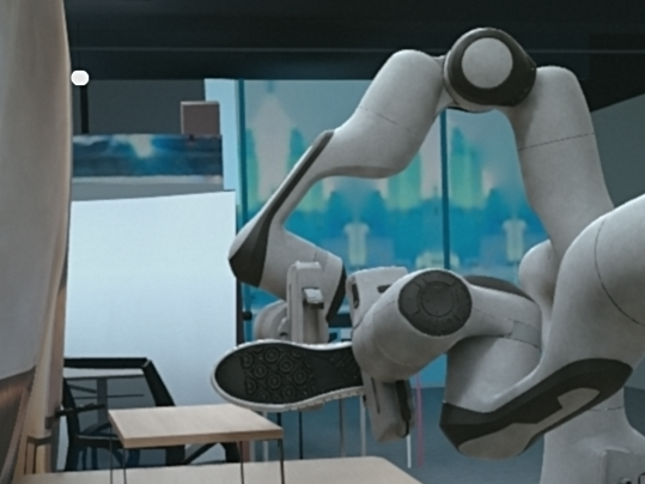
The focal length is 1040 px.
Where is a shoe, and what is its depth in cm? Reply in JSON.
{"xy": [248, 371], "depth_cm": 124.0}
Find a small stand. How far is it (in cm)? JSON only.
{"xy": [223, 419], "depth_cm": 140.4}
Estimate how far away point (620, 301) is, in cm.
83.0
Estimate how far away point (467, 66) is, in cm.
141.5
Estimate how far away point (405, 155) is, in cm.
150.5
